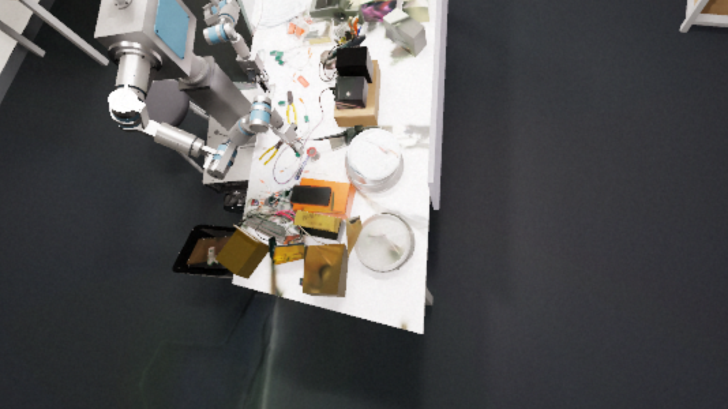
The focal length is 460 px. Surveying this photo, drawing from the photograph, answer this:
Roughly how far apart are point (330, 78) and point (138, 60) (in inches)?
30.08

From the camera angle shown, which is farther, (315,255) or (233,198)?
(233,198)

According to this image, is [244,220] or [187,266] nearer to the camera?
[244,220]

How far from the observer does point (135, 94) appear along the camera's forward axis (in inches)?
59.11

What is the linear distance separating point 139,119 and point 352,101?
2.465 feet

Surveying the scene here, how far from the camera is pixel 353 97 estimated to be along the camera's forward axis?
1785 millimetres

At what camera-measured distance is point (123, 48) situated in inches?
61.20

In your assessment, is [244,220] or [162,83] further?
[162,83]

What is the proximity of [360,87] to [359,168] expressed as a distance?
315 millimetres

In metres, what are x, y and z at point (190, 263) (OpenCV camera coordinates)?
(-0.883, 0.301, 2.371)

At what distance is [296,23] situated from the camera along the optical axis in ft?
7.016

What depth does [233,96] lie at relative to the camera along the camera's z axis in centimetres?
217.3

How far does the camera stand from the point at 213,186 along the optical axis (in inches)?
101.03

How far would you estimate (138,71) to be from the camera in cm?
156.6

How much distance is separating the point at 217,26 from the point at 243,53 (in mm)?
143

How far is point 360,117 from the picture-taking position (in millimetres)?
1864

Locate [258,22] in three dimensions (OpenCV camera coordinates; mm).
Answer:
(-502, -865, 2186)
